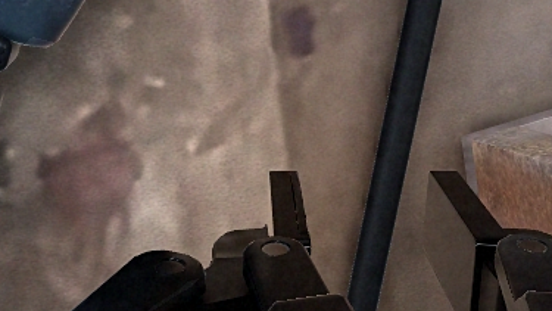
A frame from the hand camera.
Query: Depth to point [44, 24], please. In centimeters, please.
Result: Roughly 21.9 centimeters.
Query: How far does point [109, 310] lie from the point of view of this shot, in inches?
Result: Roughly 4.1 inches.
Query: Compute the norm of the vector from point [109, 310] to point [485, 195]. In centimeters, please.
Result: Around 23.9 centimeters.
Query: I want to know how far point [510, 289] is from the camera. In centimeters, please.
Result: Close to 11.2 centimeters.
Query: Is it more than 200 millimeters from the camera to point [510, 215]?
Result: yes
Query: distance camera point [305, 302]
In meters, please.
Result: Point [305, 302] sits about 0.099 meters away.
